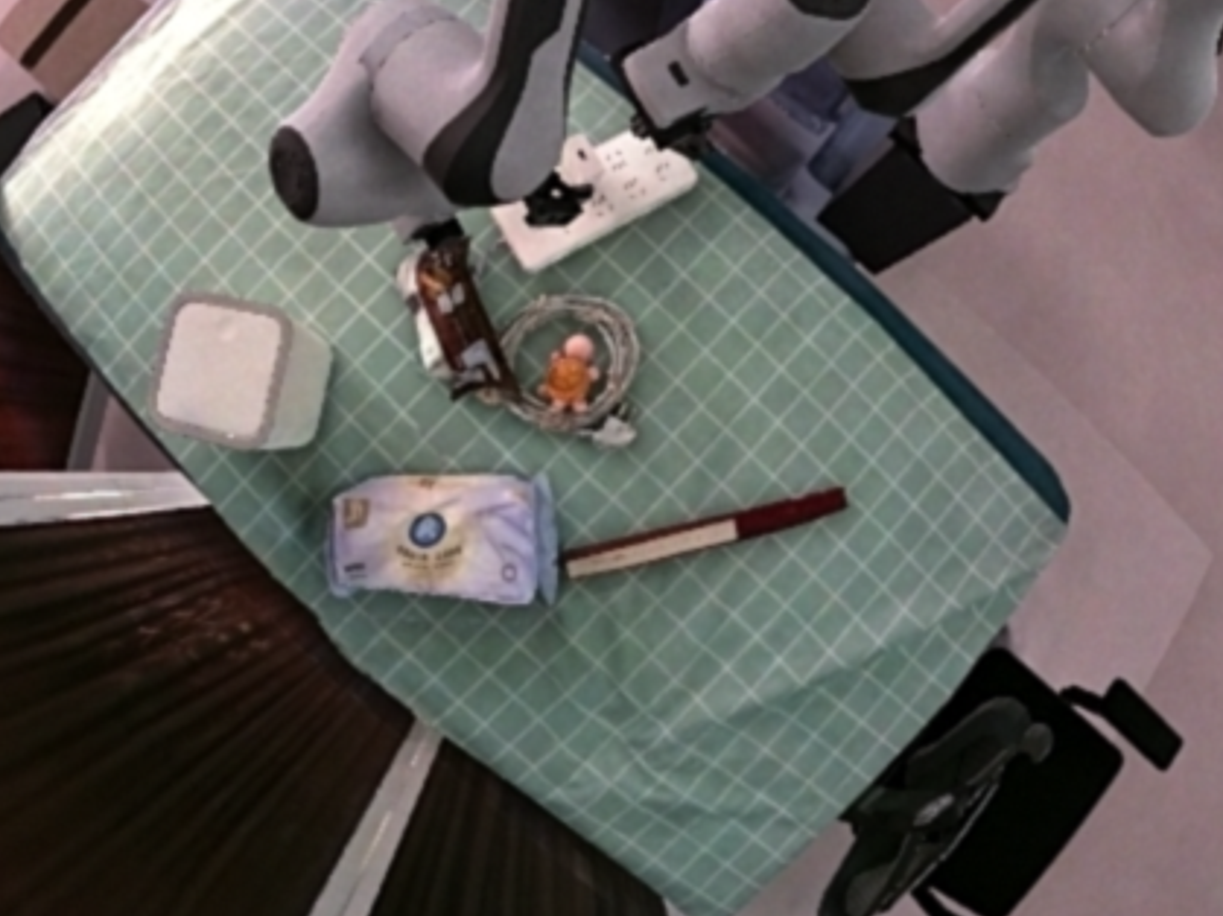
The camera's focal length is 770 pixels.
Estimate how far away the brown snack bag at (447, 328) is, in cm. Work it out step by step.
Actual size ~ 8.2 cm
Edge pixels: (420, 337), (489, 315)
Size in the image = sqrt((489 - 420)**2 + (337 - 315)**2) = 72 px
Distance = focal length * actual size / size in the image = 770 * 8.2 / 72 = 87.7 cm
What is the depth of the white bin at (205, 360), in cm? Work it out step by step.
Actual size ~ 14.2 cm
Edge pixels: (224, 446), (256, 300)
Size in the image = sqrt((256 - 224)**2 + (446 - 300)**2) = 149 px
Distance = focal length * actual size / size in the image = 770 * 14.2 / 149 = 73.4 cm
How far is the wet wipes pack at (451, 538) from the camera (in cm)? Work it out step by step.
Actual size ~ 24.7 cm
Edge pixels: (326, 538), (557, 538)
Size in the image = 557 - 326 = 231 px
Distance = focal length * actual size / size in the image = 770 * 24.7 / 231 = 82.3 cm
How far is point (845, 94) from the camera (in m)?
0.937
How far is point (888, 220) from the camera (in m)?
1.026
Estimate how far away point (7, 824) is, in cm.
32.8
